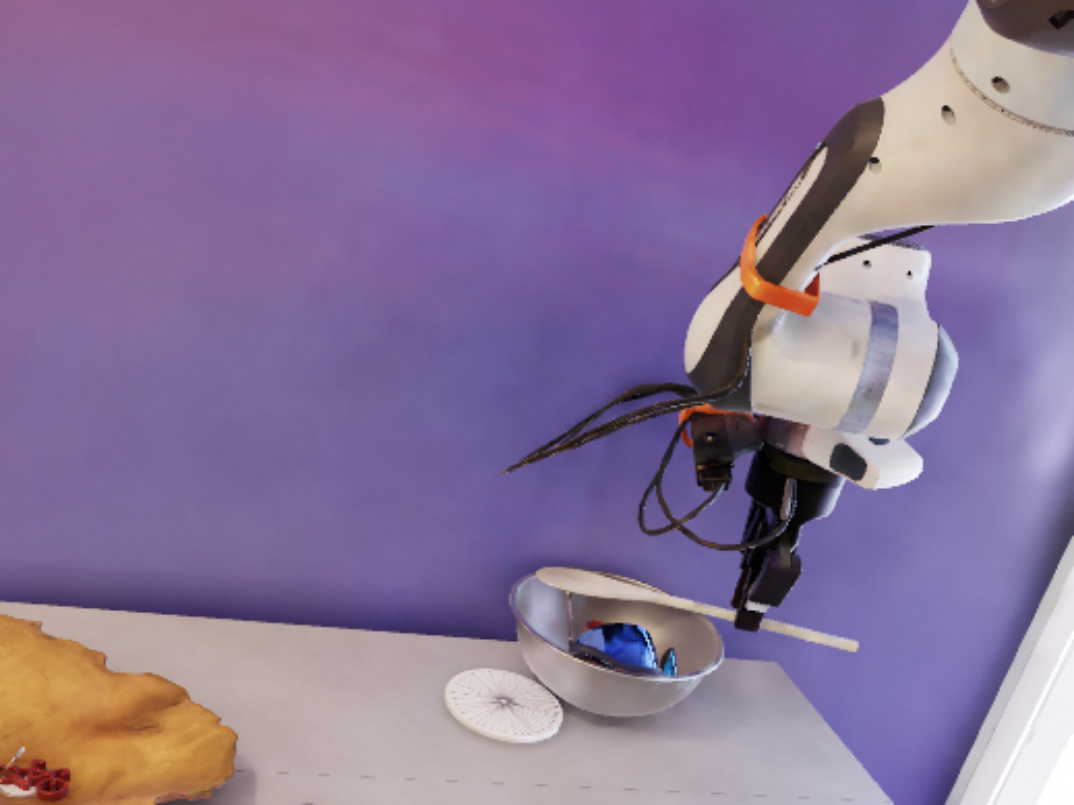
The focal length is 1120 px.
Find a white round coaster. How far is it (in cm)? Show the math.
Location: (510, 717)
Edges: (447, 687), (560, 724)
Size in pixels = sqrt((560 - 447)^2 + (724 - 687)^2) = 119 px
Real size: about 10.4 cm
Depth = focal length * real size / size in pixels = 1120 * 10.4 / 119 = 97.9 cm
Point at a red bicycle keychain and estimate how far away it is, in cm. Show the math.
Location: (19, 785)
Edges: (2, 765), (65, 795)
Size in pixels = sqrt((65 - 2)^2 + (795 - 765)^2) = 70 px
Real size: about 4.9 cm
Depth = focal length * real size / size in pixels = 1120 * 4.9 / 70 = 78.4 cm
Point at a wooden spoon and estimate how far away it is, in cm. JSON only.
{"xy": [592, 582], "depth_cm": 106.4}
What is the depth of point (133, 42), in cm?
82.3
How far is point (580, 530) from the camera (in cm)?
108.0
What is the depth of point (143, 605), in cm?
102.9
